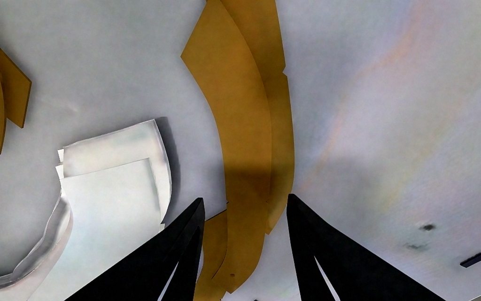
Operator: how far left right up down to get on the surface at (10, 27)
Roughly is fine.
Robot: left: 11 centimetres / up: 9 centimetres
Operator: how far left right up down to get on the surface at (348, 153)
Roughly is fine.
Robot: right: 6 centimetres / up: 2 centimetres
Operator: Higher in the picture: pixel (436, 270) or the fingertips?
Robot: the fingertips
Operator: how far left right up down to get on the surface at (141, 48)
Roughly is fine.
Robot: left: 5 centimetres / up: 8 centimetres
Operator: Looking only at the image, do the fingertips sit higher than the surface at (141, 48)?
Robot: no
